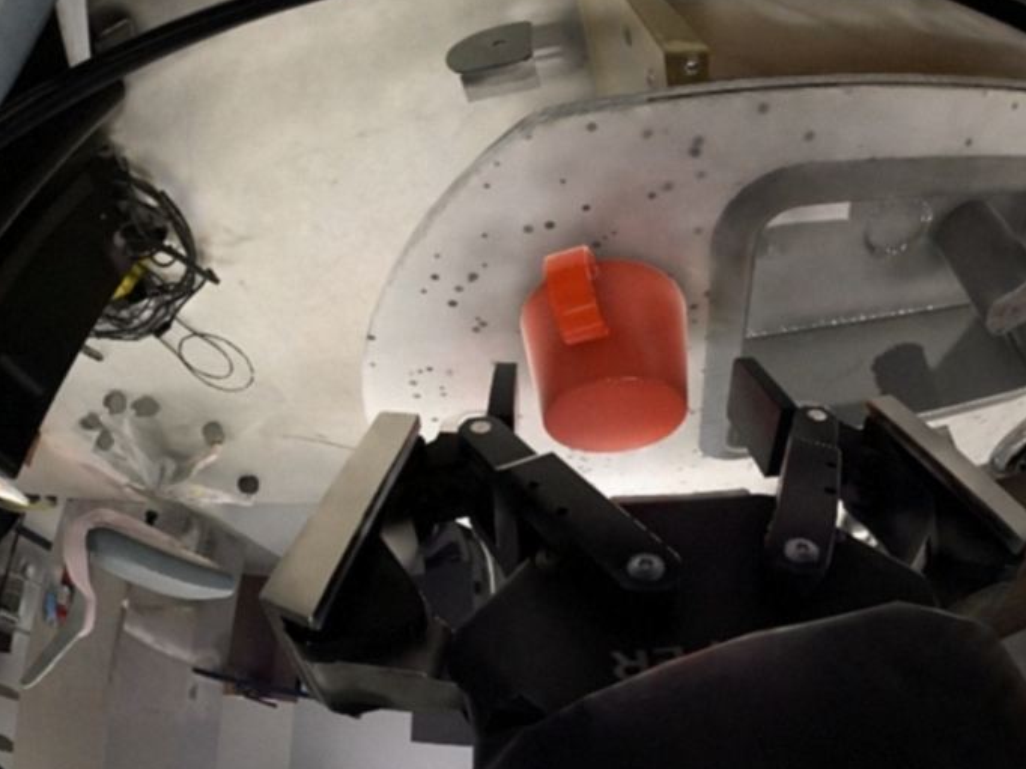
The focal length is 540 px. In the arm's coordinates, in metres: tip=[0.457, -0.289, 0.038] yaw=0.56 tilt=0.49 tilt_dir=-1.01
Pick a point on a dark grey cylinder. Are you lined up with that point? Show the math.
Dark grey cylinder: pixel (1017, 288)
Where the gripper would land: (614, 317)
Gap right in the image: about 0.204 m
Gap up in the image: about 0.014 m
Image right, in the arm's axes = (cos(yaw), sin(yaw)) = (cos(0.56), sin(0.56)) = (0.847, 0.531)
Image up, in the arm's axes = (-sin(yaw), cos(yaw)) = (-0.531, 0.847)
Move = gap right * image right + gap up * image up = 0.204 * (0.847, 0.531) + 0.014 * (-0.531, 0.847) = (0.165, 0.120) m
New position = tip + move = (0.457, -0.289) + (0.165, 0.120) = (0.622, -0.169) m
Distance to move = sqrt(0.165^2 + 0.120^2) = 0.204 m
Lined up (within 0.02 m)? 0.204 >= 0.02, so no
